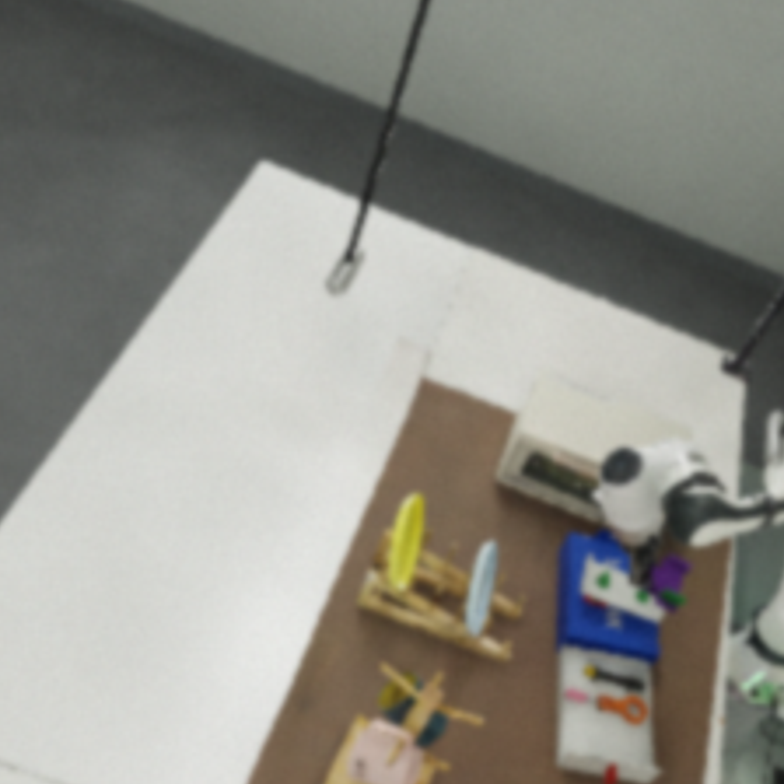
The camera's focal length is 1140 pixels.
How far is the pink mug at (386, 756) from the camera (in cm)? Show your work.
Actual span ≈ 11.0 cm
Edges: (354, 746), (419, 768)
Span in pixels = √((419 − 354)² + (768 − 746)²) = 69 px
Depth = focal length × actual span ÷ span in pixels = 1140 × 11.0 ÷ 69 = 181.7 cm
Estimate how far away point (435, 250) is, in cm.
296.0
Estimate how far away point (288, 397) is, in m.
2.479
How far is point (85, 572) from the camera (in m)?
2.060
